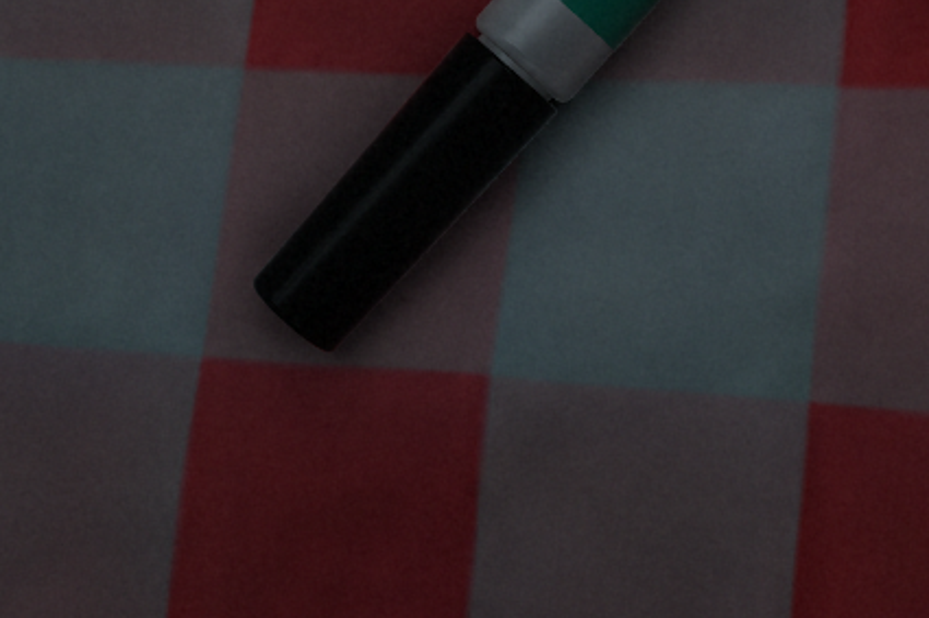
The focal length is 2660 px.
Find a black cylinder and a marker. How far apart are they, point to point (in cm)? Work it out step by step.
Black cylinder: at (405, 162), depth: about 34.1 cm
Marker: at (536, 31), depth: about 33.7 cm
Gap in the image plane: about 2.3 cm
Depth gap = 34.1 - 33.7 = 0.4 cm
Total distance = sqrt(gap in the image plane^2 + depth gap^2) = sqrt(2.3^2 + 0.4^2) = 2.3 cm
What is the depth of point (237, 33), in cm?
36.6
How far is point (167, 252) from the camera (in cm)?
36.3
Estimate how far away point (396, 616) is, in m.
0.342
